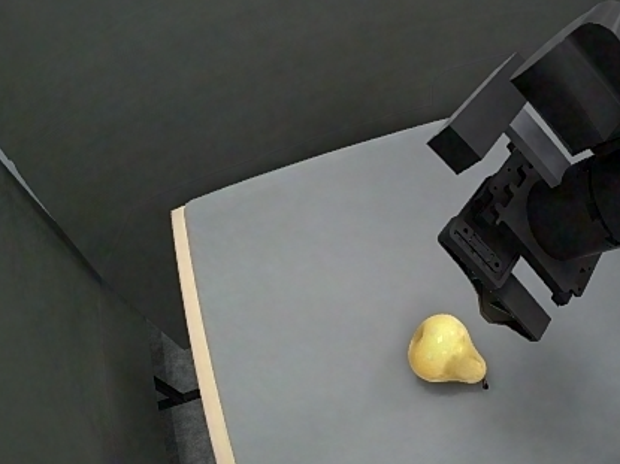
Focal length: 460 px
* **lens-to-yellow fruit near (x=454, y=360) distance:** 0.44 m
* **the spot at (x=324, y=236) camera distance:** 0.62 m
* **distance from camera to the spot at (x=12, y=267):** 0.70 m
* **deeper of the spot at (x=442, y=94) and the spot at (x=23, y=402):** the spot at (x=442, y=94)
